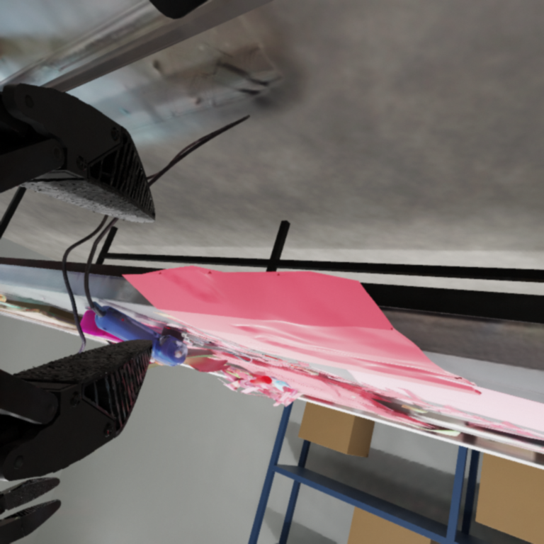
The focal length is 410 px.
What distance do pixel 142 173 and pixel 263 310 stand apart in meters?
0.109

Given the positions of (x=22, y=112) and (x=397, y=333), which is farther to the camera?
(x=397, y=333)

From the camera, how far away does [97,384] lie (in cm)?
14.2

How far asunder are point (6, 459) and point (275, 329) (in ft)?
0.611

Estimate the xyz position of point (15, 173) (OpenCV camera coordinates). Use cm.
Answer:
(-6.3, -2.4, 10.1)

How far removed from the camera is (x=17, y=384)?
10.2cm

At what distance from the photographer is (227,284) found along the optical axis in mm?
241

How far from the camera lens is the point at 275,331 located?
282 millimetres

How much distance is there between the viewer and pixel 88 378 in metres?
0.131

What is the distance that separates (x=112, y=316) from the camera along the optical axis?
44.2cm

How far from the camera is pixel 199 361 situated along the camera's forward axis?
1.857 feet

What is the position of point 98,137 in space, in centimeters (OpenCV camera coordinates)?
(-5.8, -4.5, 13.5)

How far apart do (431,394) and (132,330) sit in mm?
315

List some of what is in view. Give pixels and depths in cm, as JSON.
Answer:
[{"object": "blue glue gun", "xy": [123, 325], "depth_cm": 44.7}, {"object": "black power cord", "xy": [236, 122], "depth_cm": 51.1}, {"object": "red paper sheet", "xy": [312, 302], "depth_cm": 21.2}]

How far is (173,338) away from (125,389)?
1.028 ft

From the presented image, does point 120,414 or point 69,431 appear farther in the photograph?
point 120,414

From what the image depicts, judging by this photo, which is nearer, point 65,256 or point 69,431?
point 69,431

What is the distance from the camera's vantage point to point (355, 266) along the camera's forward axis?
1.537 metres
